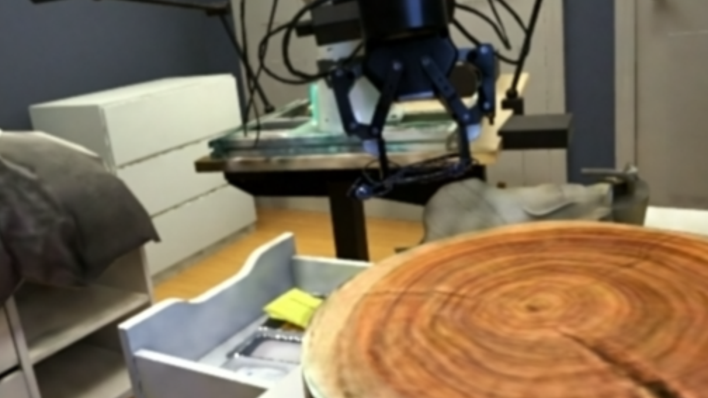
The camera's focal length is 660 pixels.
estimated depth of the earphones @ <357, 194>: 54.3cm
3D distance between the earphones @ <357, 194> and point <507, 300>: 15.7cm
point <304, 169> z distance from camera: 129.5cm
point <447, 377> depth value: 36.8cm
